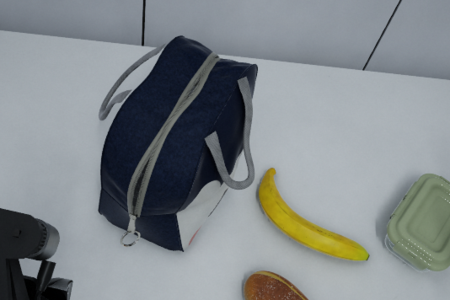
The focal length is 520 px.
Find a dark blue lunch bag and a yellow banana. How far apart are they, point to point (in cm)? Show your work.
Dark blue lunch bag: pixel (189, 172), depth ≈ 58.8 cm
Yellow banana: pixel (342, 246), depth ≈ 74.0 cm
Difference across the image ≈ 23.0 cm
Depth difference = 74.0 - 58.8 = 15.2 cm
Total distance = sqrt(difference across the image^2 + depth difference^2) = sqrt(23.0^2 + 15.2^2) = 27.6 cm
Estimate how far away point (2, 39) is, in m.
0.875
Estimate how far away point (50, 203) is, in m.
0.730
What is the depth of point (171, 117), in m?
0.590
